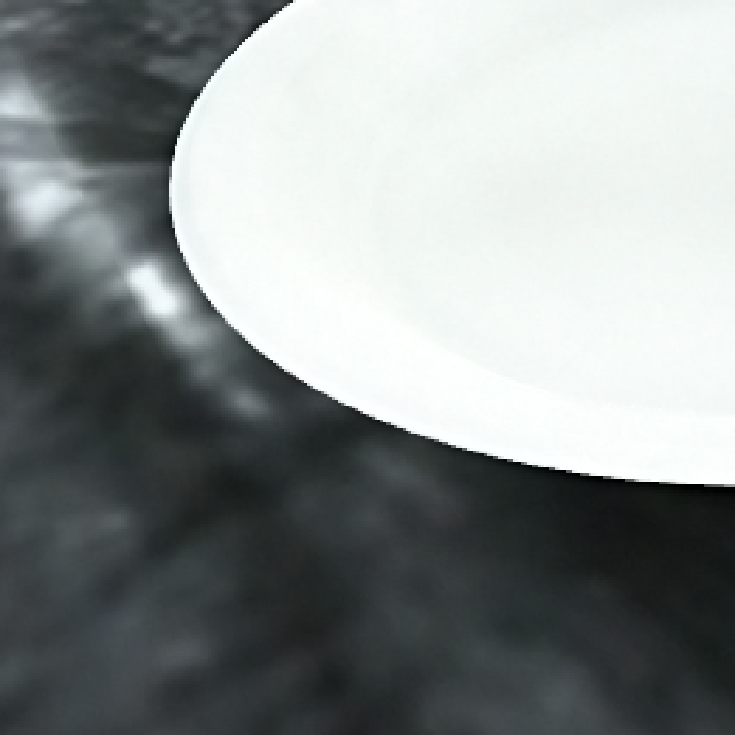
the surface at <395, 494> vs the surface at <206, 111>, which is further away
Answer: surface at <206, 111>
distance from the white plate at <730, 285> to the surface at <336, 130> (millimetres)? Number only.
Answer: 95
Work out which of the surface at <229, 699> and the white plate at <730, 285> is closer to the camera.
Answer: surface at <229, 699>
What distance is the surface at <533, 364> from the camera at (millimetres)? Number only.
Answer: 395
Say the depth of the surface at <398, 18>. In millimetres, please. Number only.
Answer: 486
